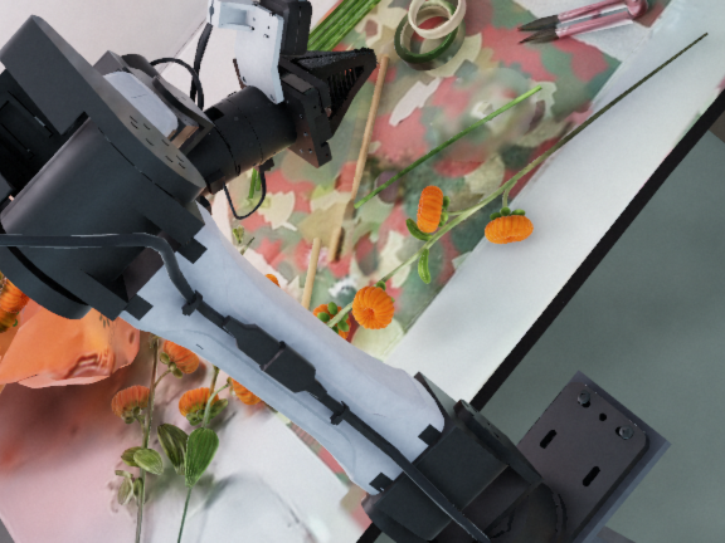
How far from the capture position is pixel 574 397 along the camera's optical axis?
0.757m

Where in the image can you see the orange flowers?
(202, 401)

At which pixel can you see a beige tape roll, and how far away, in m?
[437, 32], 0.931 m

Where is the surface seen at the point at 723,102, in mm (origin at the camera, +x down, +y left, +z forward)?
(-124, -265, 816)

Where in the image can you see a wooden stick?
[364,145]

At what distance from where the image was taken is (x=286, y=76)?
856 millimetres

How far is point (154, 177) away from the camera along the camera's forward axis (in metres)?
0.511

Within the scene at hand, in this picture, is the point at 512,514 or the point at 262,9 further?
the point at 262,9

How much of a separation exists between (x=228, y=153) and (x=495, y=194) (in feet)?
0.666

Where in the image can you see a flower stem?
[382, 308]

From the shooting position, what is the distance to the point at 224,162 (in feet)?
2.743

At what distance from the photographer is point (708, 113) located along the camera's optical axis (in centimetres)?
81.2

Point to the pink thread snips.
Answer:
[601, 6]

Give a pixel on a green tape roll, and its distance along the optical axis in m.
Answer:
(423,59), 0.939 m

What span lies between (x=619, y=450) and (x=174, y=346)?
1.276 ft

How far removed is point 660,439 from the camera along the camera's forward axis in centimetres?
72.8

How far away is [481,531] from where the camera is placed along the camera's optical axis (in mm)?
678

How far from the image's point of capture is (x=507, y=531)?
682 mm

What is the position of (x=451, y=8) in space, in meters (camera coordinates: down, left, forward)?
(-0.224, -0.075, 0.944)

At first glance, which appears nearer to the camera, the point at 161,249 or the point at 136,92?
the point at 161,249

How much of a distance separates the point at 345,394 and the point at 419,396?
54mm

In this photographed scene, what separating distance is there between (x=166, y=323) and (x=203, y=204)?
0.297 metres

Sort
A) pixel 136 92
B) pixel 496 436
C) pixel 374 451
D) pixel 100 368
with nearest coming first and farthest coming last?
pixel 374 451, pixel 496 436, pixel 136 92, pixel 100 368
